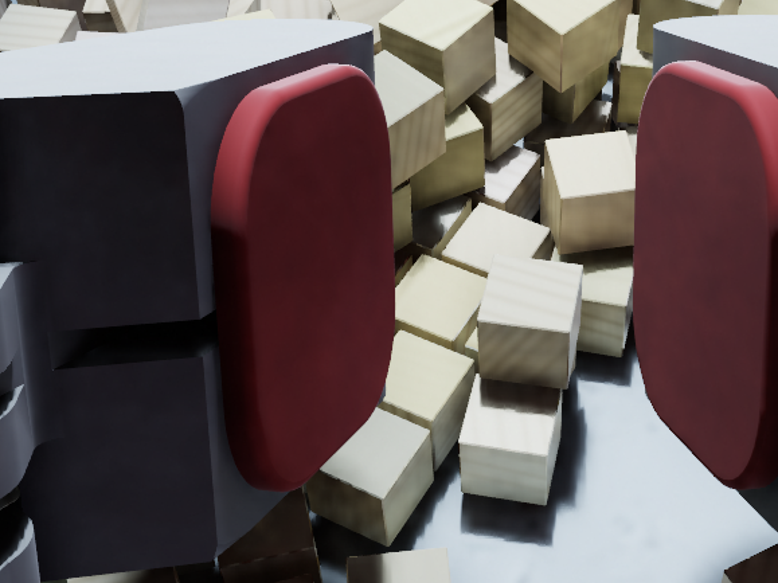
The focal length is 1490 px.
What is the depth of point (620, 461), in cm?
17.3
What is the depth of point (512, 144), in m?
0.191
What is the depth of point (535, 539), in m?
0.167
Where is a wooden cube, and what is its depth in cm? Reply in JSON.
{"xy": [542, 325], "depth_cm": 15.9}
